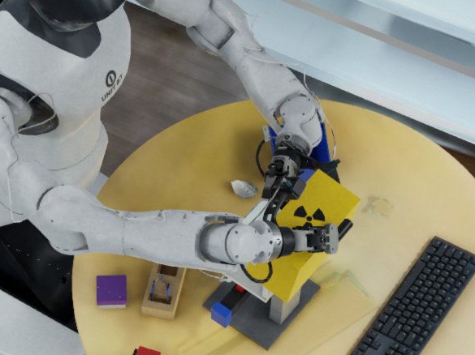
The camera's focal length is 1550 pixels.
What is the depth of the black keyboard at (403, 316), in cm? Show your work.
Physical size ≈ 12.9 cm
Edges: (385, 304), (432, 336)
Size in pixels = √((432 - 385)² + (336 - 304)²) = 57 px
Depth = focal length · physical size / size in pixels = 1550 · 12.9 / 57 = 350.8 cm
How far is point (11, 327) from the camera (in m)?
3.842
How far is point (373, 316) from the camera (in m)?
3.425
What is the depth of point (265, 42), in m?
4.540
